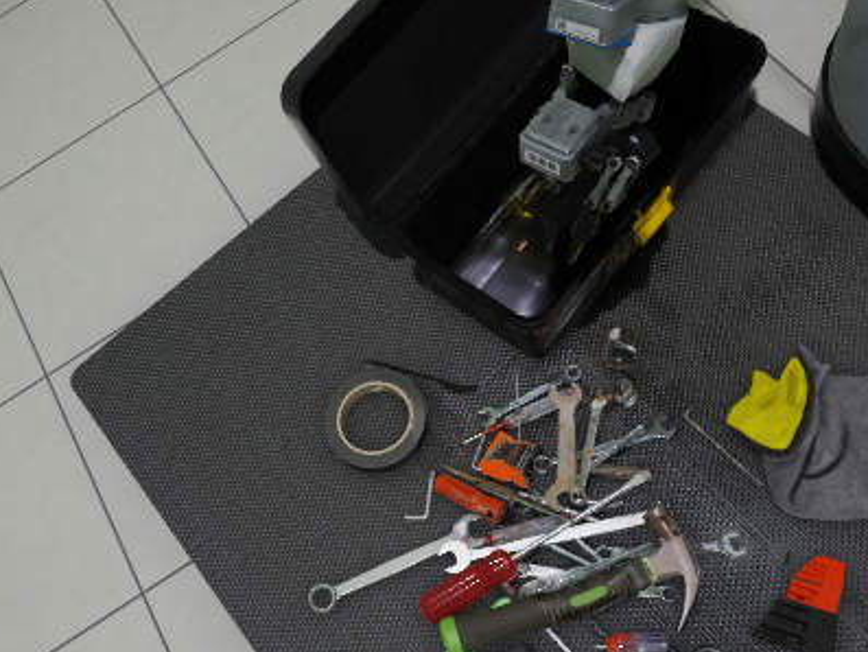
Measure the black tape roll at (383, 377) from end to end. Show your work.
True span ≈ 11.0 cm
Opposite edges: (323, 421), (427, 421)
Span in pixels = 427 - 323 = 104 px
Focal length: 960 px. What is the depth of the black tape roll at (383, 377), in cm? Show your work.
Depth = focal length * true span / span in pixels = 960 * 11.0 / 104 = 101.5 cm
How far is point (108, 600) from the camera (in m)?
1.009
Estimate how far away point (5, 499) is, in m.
1.089
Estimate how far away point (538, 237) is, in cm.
105.6
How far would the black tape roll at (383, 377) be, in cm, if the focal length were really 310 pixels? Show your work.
Depth = focal length * true span / span in pixels = 310 * 11.0 / 104 = 32.8 cm
